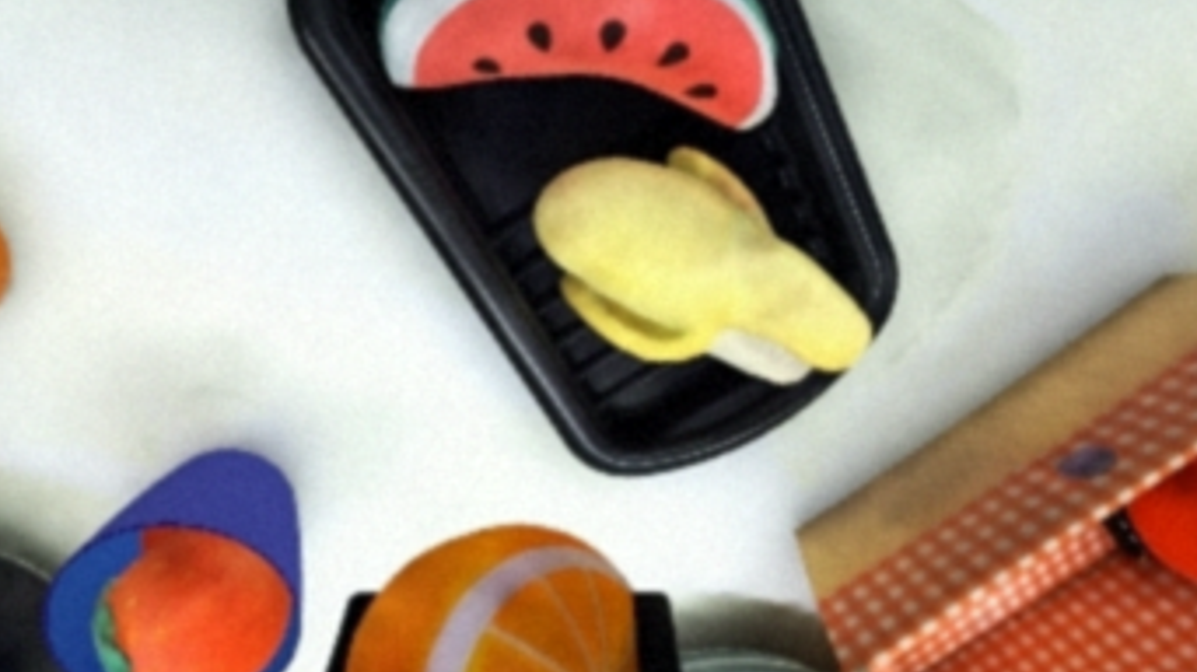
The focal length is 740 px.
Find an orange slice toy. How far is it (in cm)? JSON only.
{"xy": [526, 638], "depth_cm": 10.6}
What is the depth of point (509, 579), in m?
0.112
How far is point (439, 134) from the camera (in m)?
0.276
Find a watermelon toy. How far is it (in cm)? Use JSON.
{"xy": [666, 19], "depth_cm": 22.5}
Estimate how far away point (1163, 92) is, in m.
0.323
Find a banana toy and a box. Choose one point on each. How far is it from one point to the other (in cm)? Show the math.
Banana toy: at (729, 288), depth ≈ 25.1 cm
Box: at (911, 589), depth ≈ 29.0 cm
Gap in the image plane ≈ 14.0 cm
Depth gap = 29.0 - 25.1 = 3.9 cm
Distance = sqrt(gap in the image plane^2 + depth gap^2) = sqrt(14.0^2 + 3.9^2) = 14.5 cm
